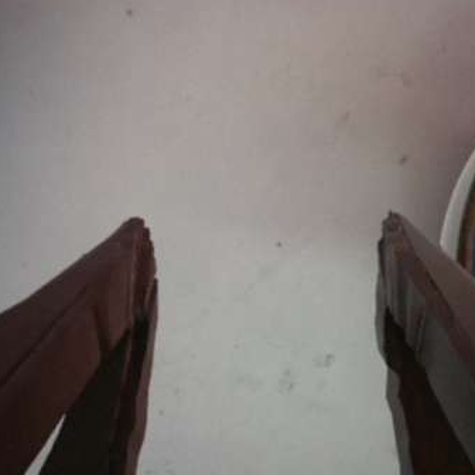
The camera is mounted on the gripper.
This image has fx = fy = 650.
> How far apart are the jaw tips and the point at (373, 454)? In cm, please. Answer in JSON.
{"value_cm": 13.4}
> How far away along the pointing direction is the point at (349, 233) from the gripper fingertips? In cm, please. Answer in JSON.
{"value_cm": 8.9}
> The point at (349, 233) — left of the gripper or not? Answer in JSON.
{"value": false}
